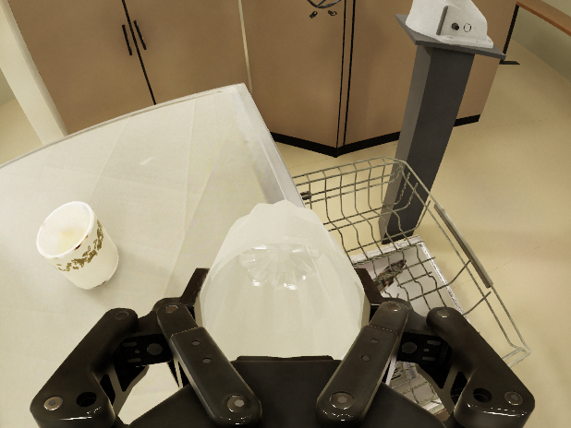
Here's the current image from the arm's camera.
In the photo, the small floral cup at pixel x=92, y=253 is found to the left of the gripper.
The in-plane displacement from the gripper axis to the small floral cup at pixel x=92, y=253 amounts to 17 cm left and 3 cm down.
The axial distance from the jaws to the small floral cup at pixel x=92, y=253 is 10 cm.
